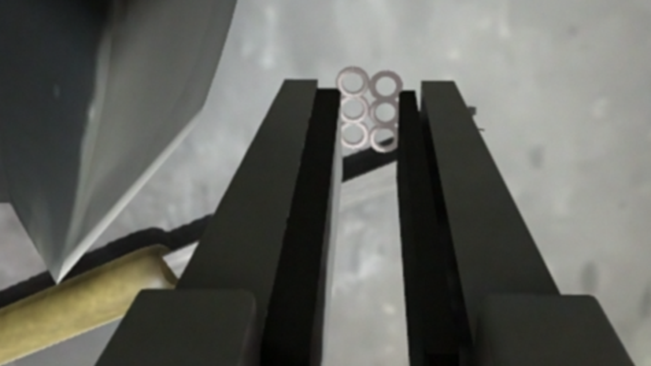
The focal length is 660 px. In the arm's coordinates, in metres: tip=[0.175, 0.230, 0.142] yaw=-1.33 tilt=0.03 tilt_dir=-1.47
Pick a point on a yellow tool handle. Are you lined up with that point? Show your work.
Yellow tool handle: at (0, 346)
Where the gripper would land: (362, 13)
Error right in the image ≈ -0.083 m
Error up in the image ≈ -0.075 m
Image right, in the arm's axes = (cos(yaw), sin(yaw)) = (cos(-1.33), sin(-1.33)) = (0.238, -0.971)
Image up, in the arm's axes = (-sin(yaw), cos(yaw)) = (0.971, 0.238)
Move = error right × image right + error up × image up = -0.083 × (0.238, -0.971) + (-0.075) × (0.971, 0.238) = (-0.093, 0.063) m
Goal = tip + move = (0.175, 0.230) + (-0.093, 0.063) = (0.082, 0.293) m
Length of the move = √((-0.093)² + 0.063²) = 0.112 m
Lined up (within 0.02 m)? 0.112 ≥ 0.02, so no
